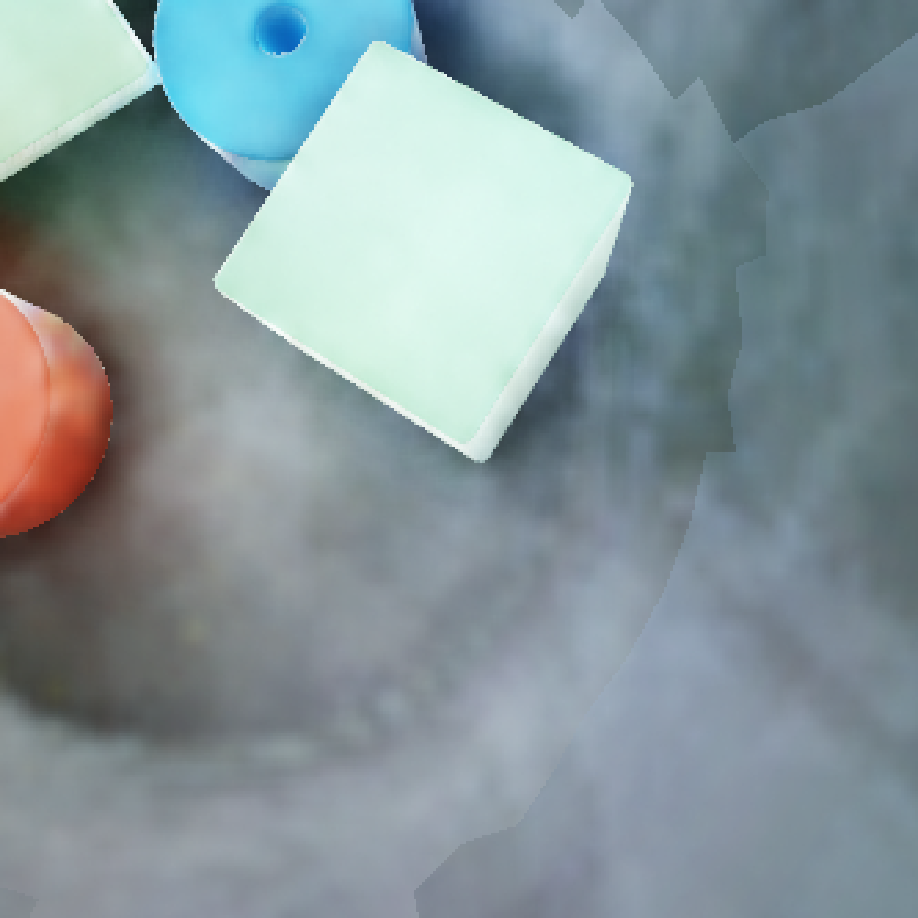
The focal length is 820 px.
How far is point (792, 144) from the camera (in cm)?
9.0
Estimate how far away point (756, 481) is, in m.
0.09
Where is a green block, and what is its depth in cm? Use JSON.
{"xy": [489, 257], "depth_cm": 8.1}
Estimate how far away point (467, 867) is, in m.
0.09
